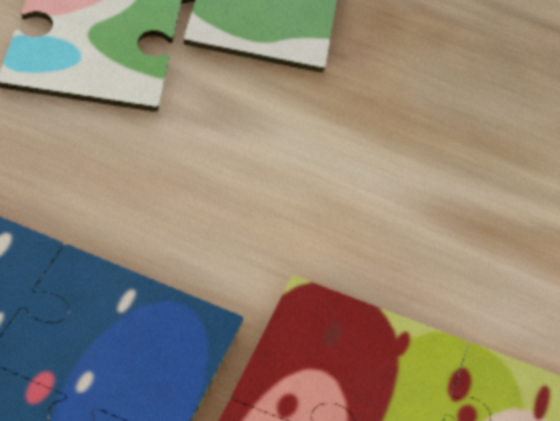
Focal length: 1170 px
**Question:** how far is it point (207, 226) to point (519, 364)
A: 10.4 centimetres
B: 7.2 centimetres
**Answer:** A

**Question:** Estimate depth: point (415, 135).
A: 40.7 centimetres
B: 27.8 centimetres
C: 13.0 centimetres
D: 19.0 centimetres
**Answer:** A

**Question:** Please tell me the depth of point (207, 226) as seen from the camera.
A: 36.5 centimetres
B: 51.1 centimetres
**Answer:** A

**Question:** I'd like the distance from the camera to point (519, 364).
A: 34.3 centimetres
B: 57.2 centimetres
C: 95.6 centimetres
**Answer:** A

**Question:** If I'm looking through this camera, how far away is point (548, 16)?
A: 72.2 centimetres
B: 30.0 centimetres
C: 46.5 centimetres
**Answer:** C

**Question:** What's the depth of point (220, 159) in this frame?
A: 75.4 centimetres
B: 19.7 centimetres
C: 147.6 centimetres
D: 38.5 centimetres
**Answer:** D

**Question:** What depth does the camera see point (410, 192) at?
A: 9.3 centimetres
B: 19.0 centimetres
C: 38.8 centimetres
D: 79.1 centimetres
**Answer:** C

